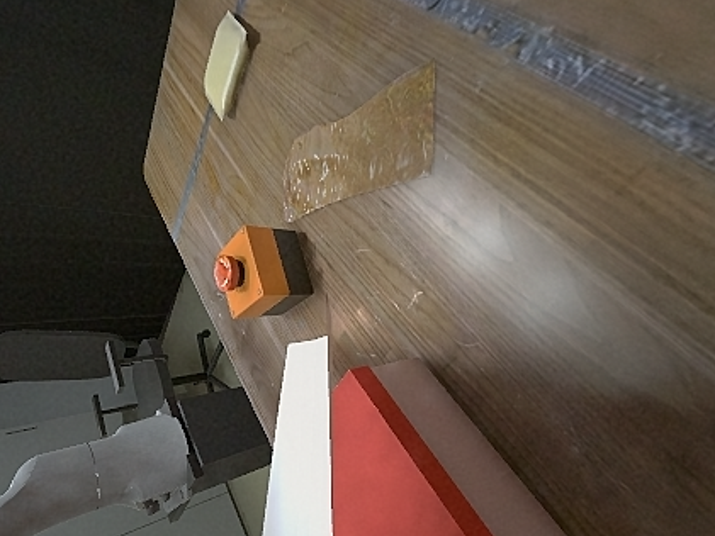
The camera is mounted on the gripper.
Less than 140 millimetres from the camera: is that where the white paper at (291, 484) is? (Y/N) N.
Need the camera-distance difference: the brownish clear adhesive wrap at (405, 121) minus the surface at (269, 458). -444 millimetres.
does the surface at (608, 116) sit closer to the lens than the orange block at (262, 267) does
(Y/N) Y.
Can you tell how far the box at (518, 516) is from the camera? 221 millimetres.
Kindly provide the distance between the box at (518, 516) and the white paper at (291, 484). 157 millimetres.
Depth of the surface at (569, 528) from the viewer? 228 millimetres.
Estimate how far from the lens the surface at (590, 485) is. 223 millimetres.
